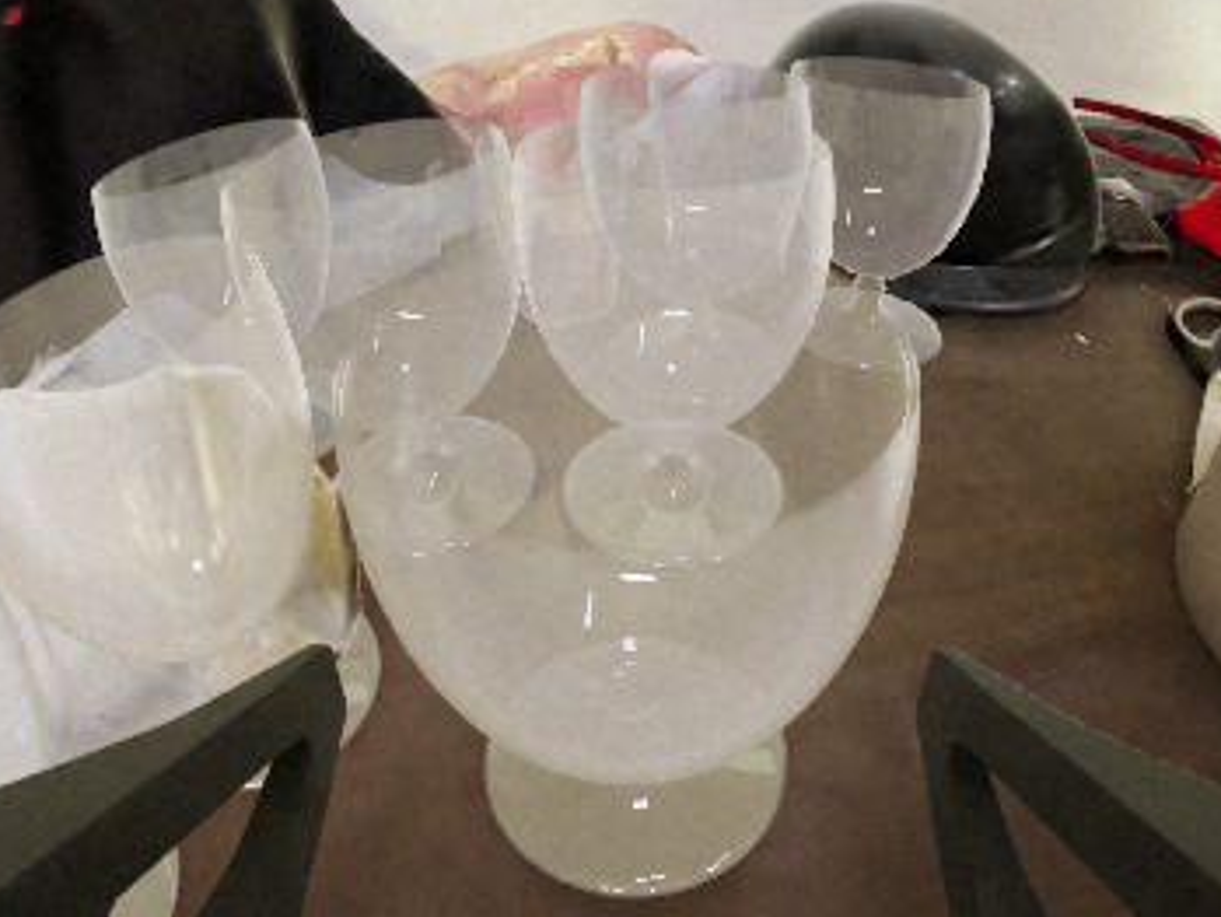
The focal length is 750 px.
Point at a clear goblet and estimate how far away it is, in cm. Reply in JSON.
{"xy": [634, 575], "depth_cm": 6.4}
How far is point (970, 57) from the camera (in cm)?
31.2
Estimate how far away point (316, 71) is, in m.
0.349
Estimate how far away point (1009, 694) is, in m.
0.080
